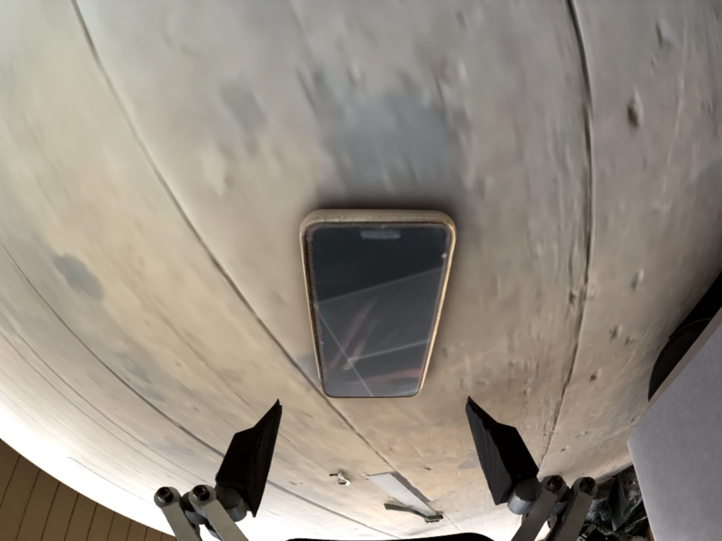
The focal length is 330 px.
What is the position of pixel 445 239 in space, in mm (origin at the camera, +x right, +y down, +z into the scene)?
(42, -15, 157)

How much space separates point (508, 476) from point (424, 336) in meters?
0.11

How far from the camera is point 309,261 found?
0.540ft

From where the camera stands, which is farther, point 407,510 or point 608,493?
point 608,493

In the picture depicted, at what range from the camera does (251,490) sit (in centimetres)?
9.4

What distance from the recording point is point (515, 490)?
8.9cm

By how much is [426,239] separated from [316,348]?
0.10 m

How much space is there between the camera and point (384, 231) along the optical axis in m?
0.15

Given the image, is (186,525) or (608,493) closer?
(186,525)

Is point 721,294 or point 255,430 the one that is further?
point 721,294

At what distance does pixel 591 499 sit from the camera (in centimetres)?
6.6

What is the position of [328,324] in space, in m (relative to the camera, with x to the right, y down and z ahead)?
(-0.019, 0.032, 0.191)

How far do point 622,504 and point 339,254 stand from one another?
3.337 feet

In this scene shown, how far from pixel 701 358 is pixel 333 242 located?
10.52 inches

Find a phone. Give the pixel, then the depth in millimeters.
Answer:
(361, 279), 171 millimeters

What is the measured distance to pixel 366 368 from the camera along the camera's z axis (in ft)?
0.71

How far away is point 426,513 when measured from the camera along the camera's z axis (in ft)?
1.85

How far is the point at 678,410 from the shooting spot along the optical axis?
0.15 m
